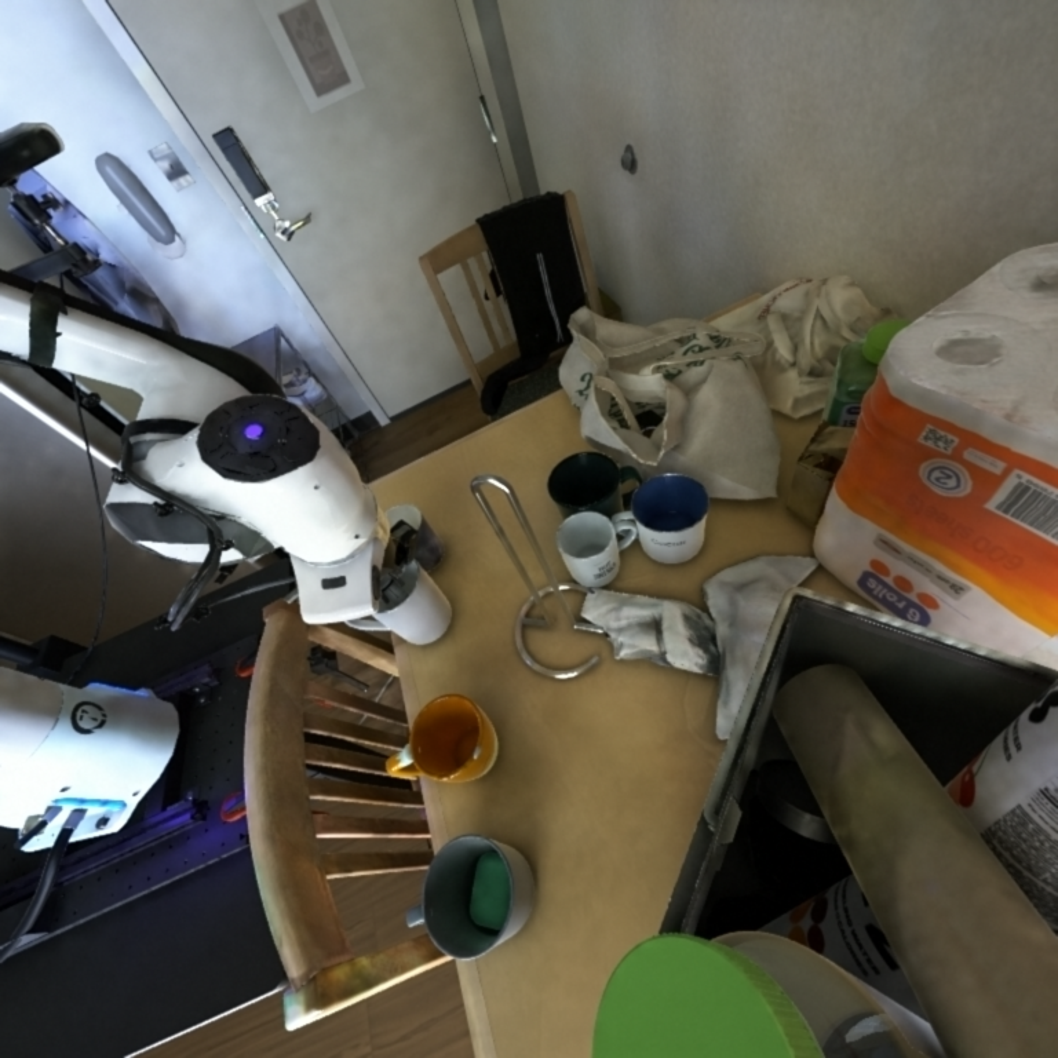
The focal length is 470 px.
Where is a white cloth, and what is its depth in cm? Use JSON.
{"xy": [679, 645], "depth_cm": 54.4}
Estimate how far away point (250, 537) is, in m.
0.352
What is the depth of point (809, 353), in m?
0.700
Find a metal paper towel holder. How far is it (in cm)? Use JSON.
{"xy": [481, 477], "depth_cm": 40.1}
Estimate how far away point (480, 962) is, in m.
0.462
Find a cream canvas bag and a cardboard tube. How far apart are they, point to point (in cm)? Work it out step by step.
Cream canvas bag: at (615, 367), depth ≈ 82.9 cm
Cardboard tube: at (944, 887), depth ≈ 15.8 cm
Difference across the image ≈ 40.6 cm
Depth difference = 82.9 - 15.8 = 67.1 cm
Total distance = sqrt(difference across the image^2 + depth difference^2) = sqrt(40.6^2 + 67.1^2) = 78.4 cm
